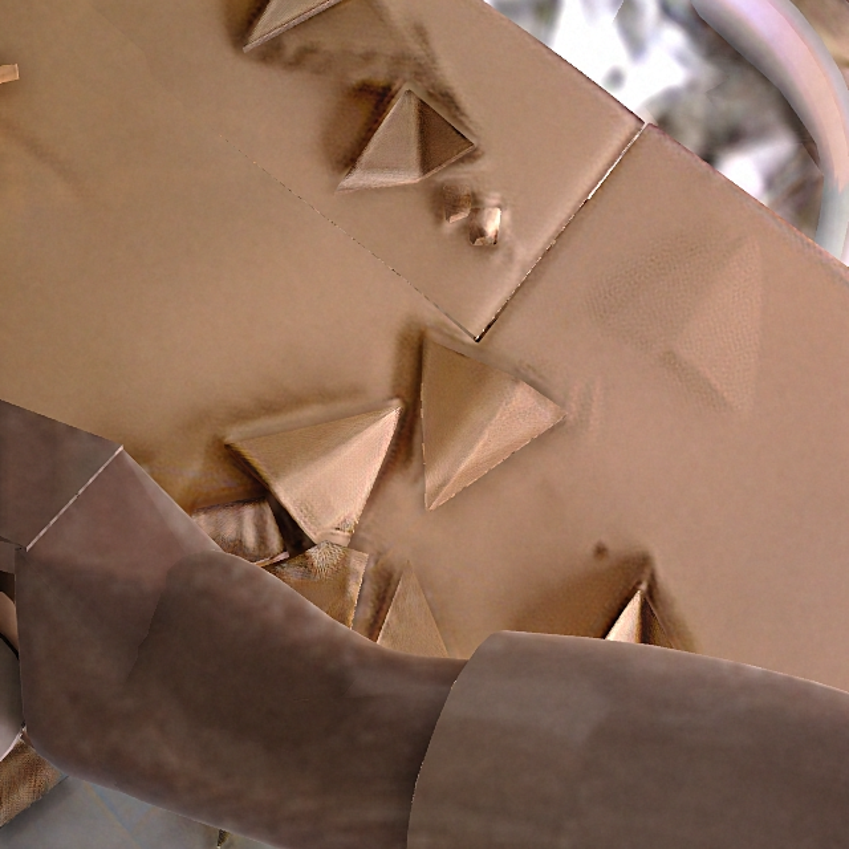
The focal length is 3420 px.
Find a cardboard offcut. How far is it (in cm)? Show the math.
Position in the image: (466, 401)
Edges: (421, 356), (498, 464)
Apparent size = √((498 − 421)² + (464 − 356)²) = 133 px
Real size ≈ 4.5 cm
Distance from the camera = focal length × real size / apparent size = 3420 × 4.5 / 133 = 115.7 cm
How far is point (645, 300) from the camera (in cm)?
116.5
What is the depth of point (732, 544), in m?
1.150
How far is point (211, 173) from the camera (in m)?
1.154
